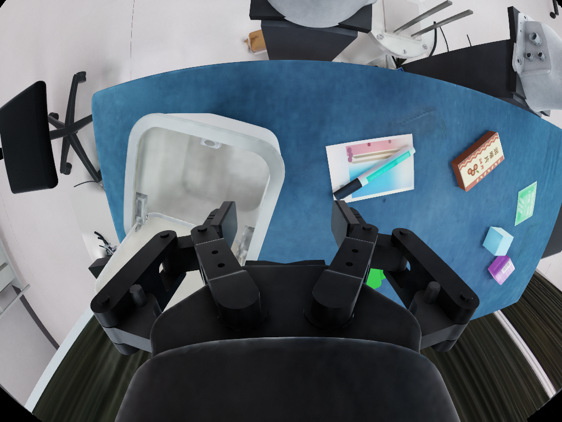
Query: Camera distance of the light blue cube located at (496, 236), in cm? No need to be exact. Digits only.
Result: 37
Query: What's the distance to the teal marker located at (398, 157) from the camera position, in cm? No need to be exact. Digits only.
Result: 32
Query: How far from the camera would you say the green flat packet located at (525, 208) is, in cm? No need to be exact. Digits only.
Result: 37
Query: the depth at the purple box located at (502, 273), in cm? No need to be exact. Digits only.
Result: 41
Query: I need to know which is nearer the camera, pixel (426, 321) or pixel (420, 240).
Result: pixel (426, 321)
